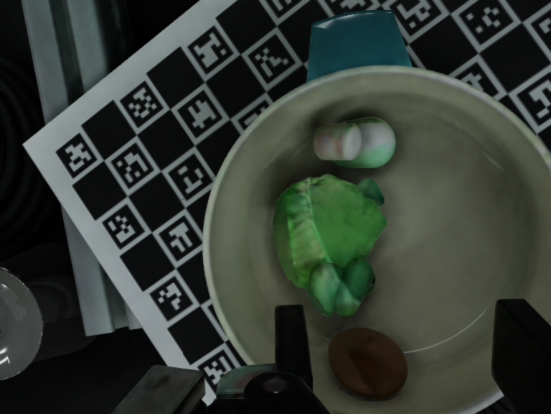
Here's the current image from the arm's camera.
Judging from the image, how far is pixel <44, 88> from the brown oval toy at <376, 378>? 20.5 centimeters
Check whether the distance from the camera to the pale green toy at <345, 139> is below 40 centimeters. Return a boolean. True
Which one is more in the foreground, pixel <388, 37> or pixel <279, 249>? Pixel <388, 37>
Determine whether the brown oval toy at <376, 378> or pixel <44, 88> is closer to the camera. The brown oval toy at <376, 378>
